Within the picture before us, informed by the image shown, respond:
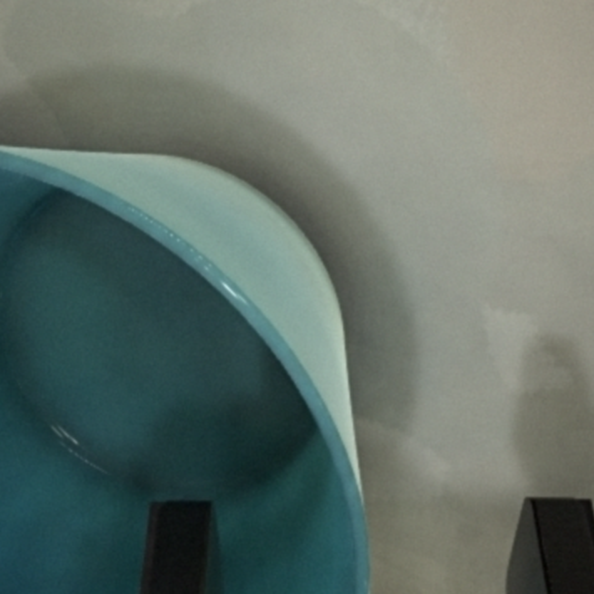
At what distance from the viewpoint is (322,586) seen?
148 millimetres

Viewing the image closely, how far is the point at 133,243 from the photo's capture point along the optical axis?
7.29 inches

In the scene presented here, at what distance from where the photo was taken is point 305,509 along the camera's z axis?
6.78 inches

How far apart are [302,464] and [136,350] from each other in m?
0.036

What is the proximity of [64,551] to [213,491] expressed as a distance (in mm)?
29

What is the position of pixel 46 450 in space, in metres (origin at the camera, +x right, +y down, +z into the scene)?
(-0.047, 0.029, 0.200)

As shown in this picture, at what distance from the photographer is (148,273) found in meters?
0.187

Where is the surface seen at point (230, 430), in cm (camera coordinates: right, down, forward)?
(-1.2, 2.4, 19.4)

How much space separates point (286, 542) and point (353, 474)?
0.186 feet

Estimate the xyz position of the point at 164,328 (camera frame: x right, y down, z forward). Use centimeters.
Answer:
(-2.3, 0.6, 19.0)

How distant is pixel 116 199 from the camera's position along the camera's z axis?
114 millimetres

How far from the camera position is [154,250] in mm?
185

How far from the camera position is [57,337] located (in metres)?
0.196

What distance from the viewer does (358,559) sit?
0.122 meters

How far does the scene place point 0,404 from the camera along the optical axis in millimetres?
197
